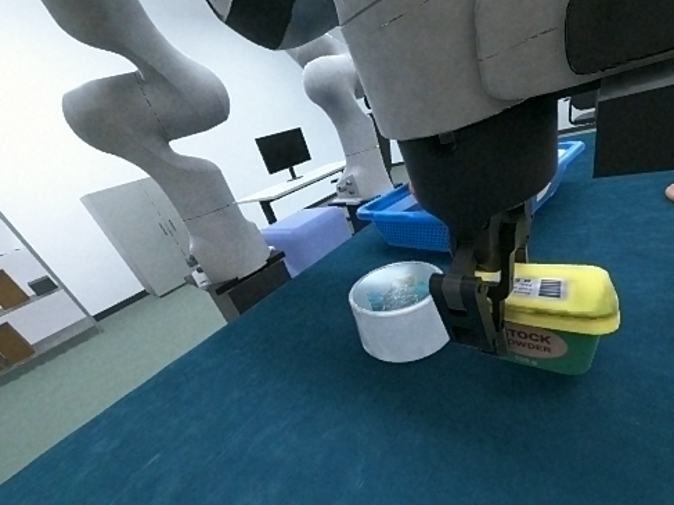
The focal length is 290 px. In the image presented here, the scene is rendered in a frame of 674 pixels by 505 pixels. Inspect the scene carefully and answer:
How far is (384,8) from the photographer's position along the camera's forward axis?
0.099 meters

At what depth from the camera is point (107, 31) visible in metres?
0.454

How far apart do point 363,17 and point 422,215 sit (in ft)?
1.026

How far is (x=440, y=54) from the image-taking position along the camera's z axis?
9.8 centimetres

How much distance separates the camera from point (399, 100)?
116mm

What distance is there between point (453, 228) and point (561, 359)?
0.403 feet

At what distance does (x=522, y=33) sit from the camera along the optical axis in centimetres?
8.7

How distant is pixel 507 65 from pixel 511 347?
181mm

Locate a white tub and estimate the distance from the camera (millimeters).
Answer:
[410, 327], 250 millimeters

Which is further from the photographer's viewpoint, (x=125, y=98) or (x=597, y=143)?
(x=125, y=98)

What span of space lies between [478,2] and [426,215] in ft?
1.040

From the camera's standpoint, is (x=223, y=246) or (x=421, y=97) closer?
(x=421, y=97)

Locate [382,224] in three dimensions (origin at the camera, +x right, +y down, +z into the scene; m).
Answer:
(0.085, -0.045, 0.501)

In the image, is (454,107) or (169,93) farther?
(169,93)

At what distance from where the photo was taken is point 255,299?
0.638 m

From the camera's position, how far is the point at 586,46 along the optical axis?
3.21 inches

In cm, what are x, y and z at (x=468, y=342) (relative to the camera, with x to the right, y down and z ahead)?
(8.0, 5.5, 16.1)

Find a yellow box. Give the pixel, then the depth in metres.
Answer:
[561,332], 0.163 metres

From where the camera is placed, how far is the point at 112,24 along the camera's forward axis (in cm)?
45.3
